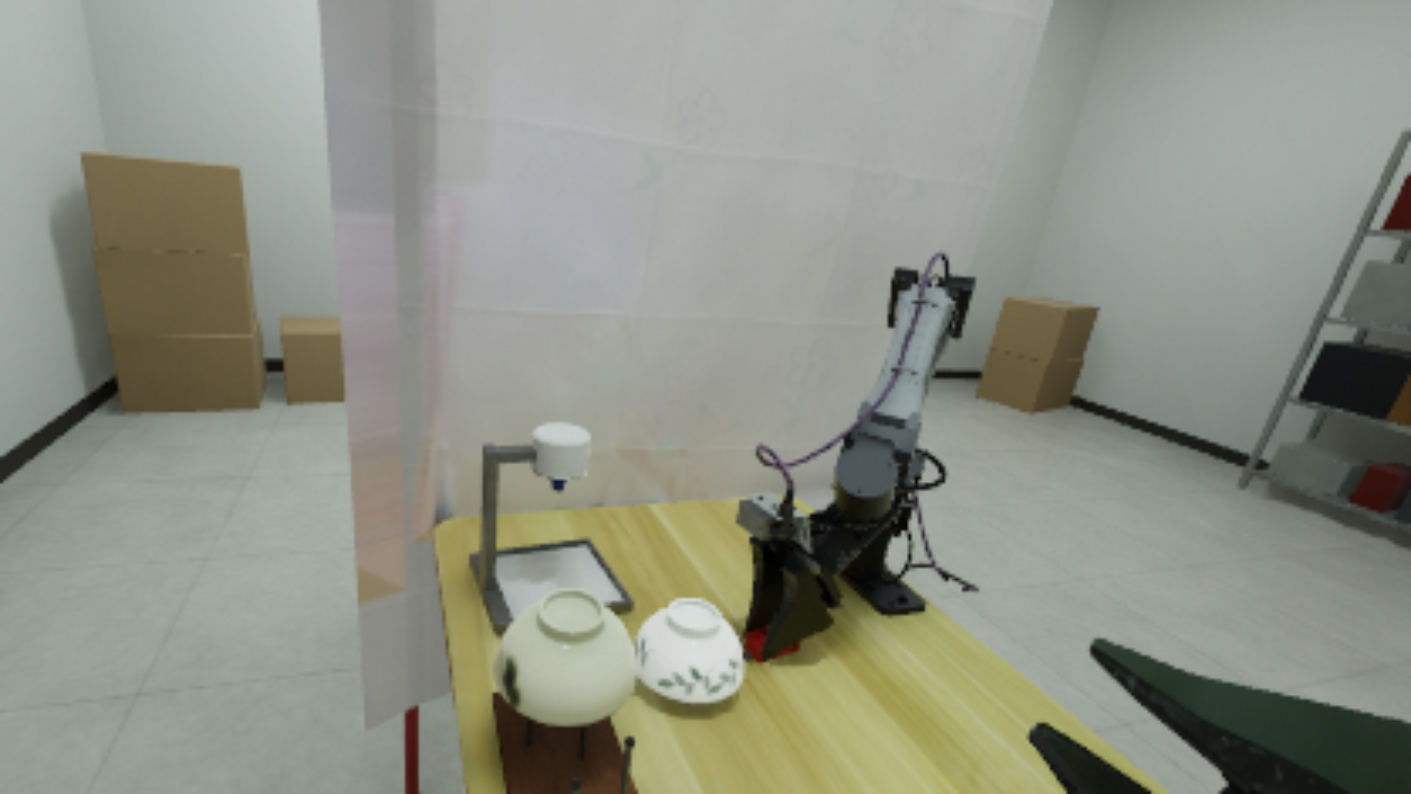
The real-world width of the white bowl near (592,670) is close to 101 millimeters.
By my estimate, the white bowl near (592,670) is 482 millimeters from the camera.
By my estimate, the grey framed stand is 763 millimeters from the camera.
The white leaf patterned bowl near (693,636) appears at a camera distance of 614 millimeters.
